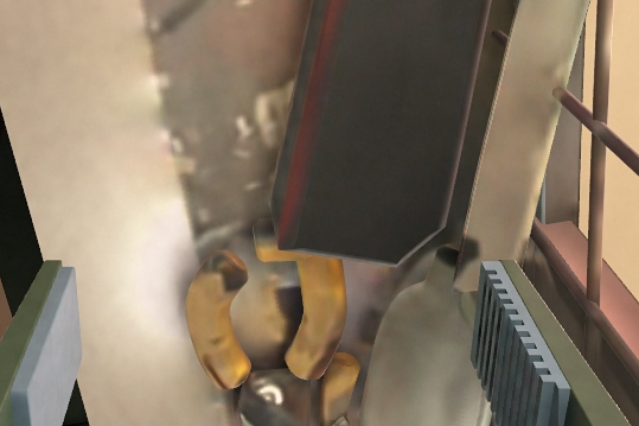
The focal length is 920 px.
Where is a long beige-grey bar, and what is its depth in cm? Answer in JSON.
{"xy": [566, 8], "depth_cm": 23.3}
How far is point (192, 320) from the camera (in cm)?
30.3
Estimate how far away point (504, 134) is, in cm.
25.3
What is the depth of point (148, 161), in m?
0.296
